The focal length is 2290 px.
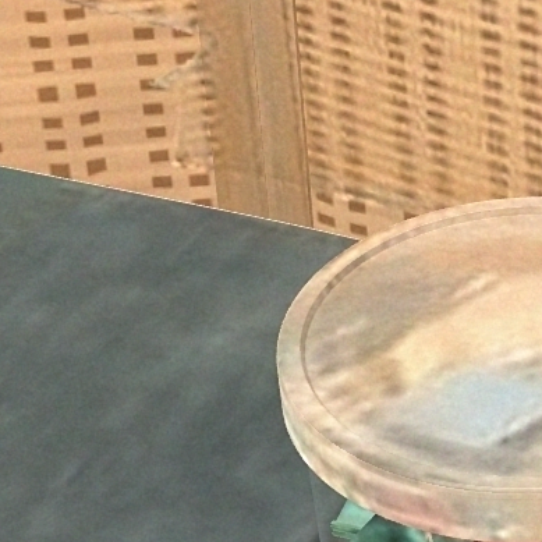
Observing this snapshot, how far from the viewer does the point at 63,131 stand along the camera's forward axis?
1480 millimetres

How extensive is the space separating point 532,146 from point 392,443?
35.83 inches

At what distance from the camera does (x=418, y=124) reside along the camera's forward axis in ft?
4.561

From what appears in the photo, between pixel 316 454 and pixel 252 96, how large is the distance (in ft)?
3.327

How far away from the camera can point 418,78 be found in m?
1.371

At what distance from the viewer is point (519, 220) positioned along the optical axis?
0.510m

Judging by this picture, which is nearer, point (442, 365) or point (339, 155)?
point (442, 365)

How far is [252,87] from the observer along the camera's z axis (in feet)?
4.775

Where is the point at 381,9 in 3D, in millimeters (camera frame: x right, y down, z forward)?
(65, -155, 1361)

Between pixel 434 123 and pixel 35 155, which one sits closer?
pixel 434 123

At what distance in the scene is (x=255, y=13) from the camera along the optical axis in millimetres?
1423

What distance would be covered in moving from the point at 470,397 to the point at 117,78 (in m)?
1.019

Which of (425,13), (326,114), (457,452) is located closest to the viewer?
(457,452)

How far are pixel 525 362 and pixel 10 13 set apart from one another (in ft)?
3.299

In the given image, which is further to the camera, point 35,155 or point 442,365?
point 35,155

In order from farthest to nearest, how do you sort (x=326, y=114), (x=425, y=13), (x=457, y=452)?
(x=326, y=114) → (x=425, y=13) → (x=457, y=452)

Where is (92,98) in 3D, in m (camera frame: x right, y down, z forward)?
(-0.114, -0.110, 1.465)

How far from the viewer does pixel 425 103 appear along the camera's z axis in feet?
4.520

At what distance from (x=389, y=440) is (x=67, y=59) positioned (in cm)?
102.5

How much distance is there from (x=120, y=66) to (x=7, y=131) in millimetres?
89

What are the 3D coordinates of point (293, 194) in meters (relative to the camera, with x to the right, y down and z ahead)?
(0.014, -0.050, 1.486)

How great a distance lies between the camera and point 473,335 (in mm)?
476

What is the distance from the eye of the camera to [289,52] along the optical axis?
1.422 m
